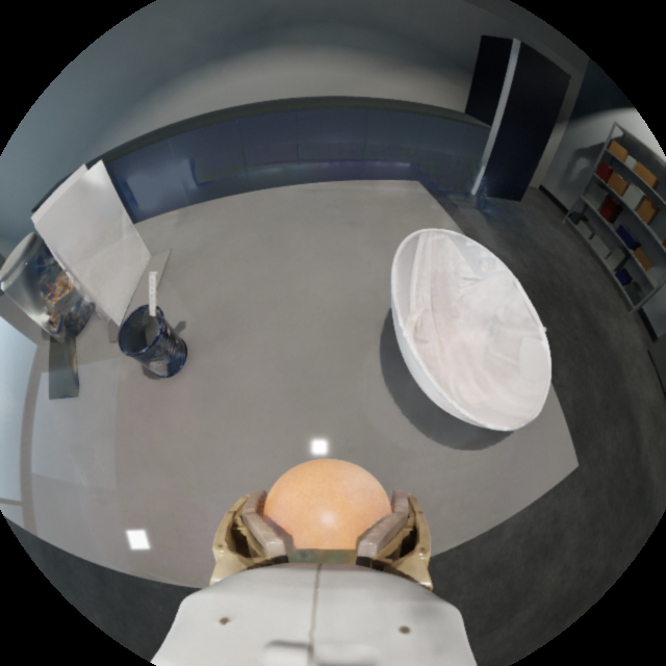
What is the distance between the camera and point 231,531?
4.19 inches

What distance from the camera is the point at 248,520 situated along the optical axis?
0.108m

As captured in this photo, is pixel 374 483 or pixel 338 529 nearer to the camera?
pixel 338 529

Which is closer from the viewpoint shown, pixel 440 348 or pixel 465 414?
pixel 465 414

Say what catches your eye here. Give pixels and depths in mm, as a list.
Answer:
- dark cup (133, 331): 357 mm
- white bowl (540, 355): 341 mm
- sign stand (105, 257): 375 mm
- flat gray sheet (63, 378): 365 mm
- white cloth (441, 328): 411 mm
- utensil (153, 276): 312 mm

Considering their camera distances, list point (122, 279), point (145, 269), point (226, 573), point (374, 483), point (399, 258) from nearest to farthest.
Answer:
1. point (226, 573)
2. point (374, 483)
3. point (399, 258)
4. point (122, 279)
5. point (145, 269)

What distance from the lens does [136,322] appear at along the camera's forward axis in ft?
1.177

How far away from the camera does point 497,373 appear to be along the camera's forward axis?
370 mm

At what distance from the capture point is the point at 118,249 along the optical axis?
16.17 inches

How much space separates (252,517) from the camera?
10.9 centimetres

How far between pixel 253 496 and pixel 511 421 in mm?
311

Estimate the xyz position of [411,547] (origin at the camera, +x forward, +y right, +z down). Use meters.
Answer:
(0.107, 0.045, 0.122)

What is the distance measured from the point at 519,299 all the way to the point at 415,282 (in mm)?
216

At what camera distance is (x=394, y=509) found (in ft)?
0.412

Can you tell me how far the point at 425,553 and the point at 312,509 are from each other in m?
0.063

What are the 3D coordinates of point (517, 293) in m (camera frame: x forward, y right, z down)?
(0.386, 0.336, -0.071)

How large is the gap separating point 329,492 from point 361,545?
39mm

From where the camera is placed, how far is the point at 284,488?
133mm
